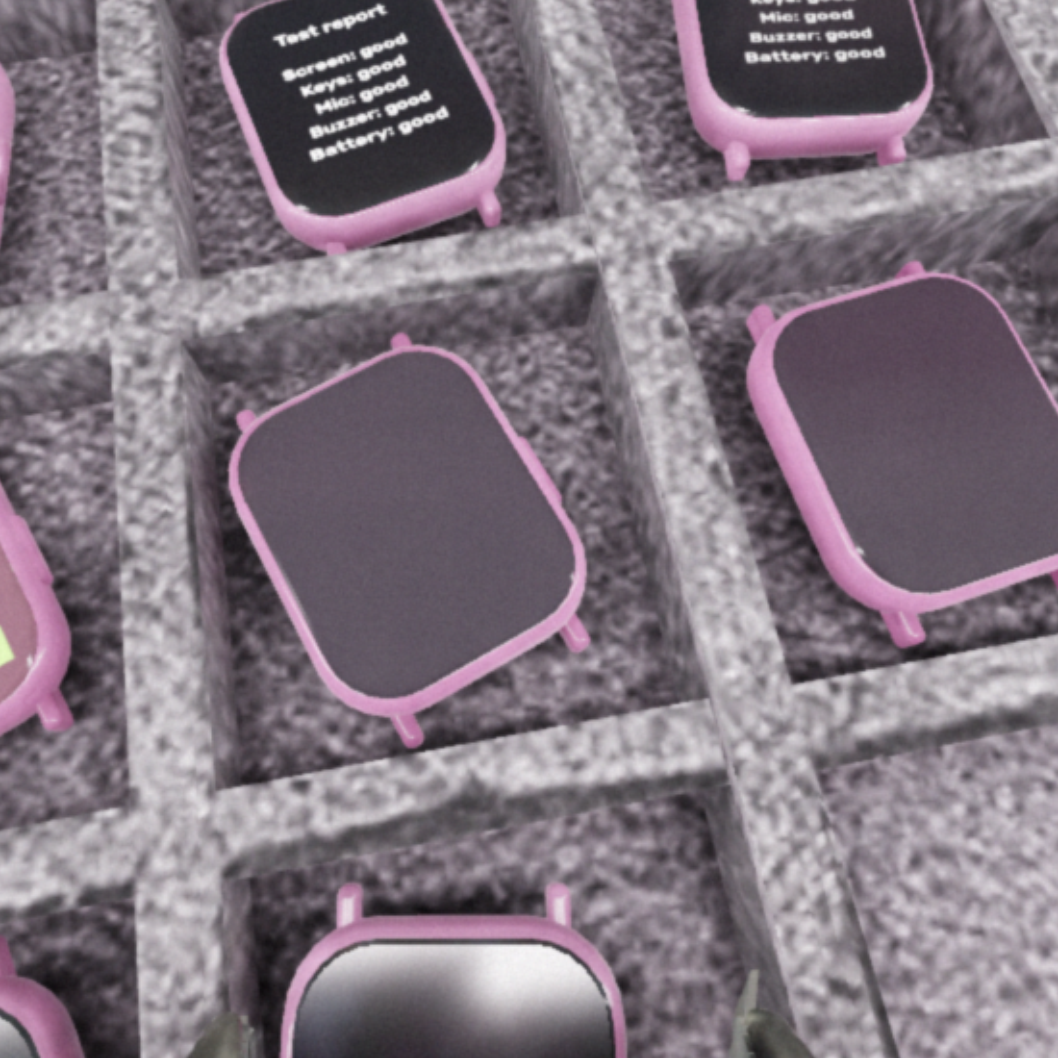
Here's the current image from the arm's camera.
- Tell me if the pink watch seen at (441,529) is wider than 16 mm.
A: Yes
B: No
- A
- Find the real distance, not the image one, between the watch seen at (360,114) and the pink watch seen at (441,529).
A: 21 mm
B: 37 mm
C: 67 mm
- C
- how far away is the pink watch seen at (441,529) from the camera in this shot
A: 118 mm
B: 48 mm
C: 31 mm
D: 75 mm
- A
